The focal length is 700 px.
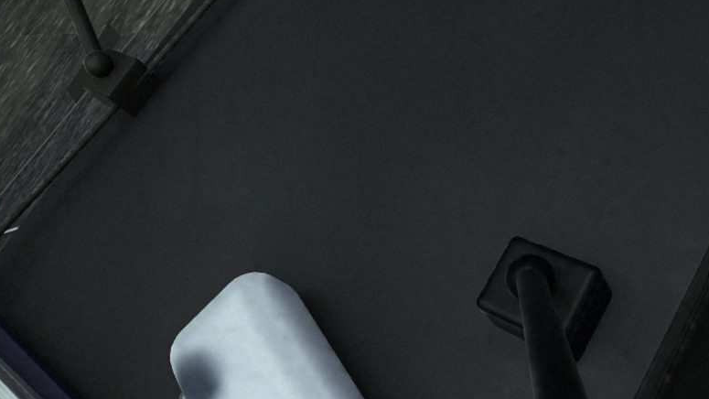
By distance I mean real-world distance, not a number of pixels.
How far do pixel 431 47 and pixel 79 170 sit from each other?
39.0cm

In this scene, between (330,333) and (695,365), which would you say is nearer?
(330,333)

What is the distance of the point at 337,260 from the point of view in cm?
51.8

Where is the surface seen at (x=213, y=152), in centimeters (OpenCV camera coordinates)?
(-12.7, -4.3, 64.9)

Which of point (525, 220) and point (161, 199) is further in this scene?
point (161, 199)

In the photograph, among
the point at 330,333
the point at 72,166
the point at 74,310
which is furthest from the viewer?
the point at 72,166

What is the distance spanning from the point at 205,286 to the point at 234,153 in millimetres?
128

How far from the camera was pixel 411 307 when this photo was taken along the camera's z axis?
468 mm

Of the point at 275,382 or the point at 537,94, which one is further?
the point at 537,94

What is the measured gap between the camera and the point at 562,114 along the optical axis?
0.482 meters

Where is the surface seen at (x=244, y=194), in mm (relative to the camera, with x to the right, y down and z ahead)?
(-92, -4, 602)

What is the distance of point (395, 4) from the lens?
628 mm

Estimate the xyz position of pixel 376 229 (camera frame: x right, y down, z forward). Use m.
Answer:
(0.016, 0.022, 0.514)

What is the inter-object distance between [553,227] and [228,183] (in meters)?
0.296

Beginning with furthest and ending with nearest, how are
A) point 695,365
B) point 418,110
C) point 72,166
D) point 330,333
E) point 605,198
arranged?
point 695,365, point 72,166, point 418,110, point 330,333, point 605,198

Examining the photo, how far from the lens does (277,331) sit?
1.442 feet

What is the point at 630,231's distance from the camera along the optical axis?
0.416 m

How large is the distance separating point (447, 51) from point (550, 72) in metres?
0.095

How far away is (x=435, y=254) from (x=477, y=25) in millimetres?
205

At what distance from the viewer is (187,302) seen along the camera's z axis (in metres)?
0.572

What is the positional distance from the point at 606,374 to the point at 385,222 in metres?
0.194

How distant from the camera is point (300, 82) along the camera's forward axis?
25.12 inches

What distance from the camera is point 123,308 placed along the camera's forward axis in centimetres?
60.6
